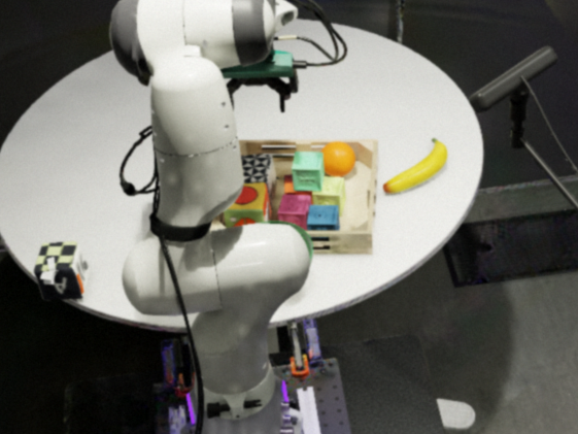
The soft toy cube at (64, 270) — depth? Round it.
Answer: about 2.4 m
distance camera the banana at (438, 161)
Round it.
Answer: about 2.6 m
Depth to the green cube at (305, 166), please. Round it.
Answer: about 2.5 m
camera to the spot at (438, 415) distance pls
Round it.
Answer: about 2.1 m
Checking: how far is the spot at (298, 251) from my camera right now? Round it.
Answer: about 1.8 m
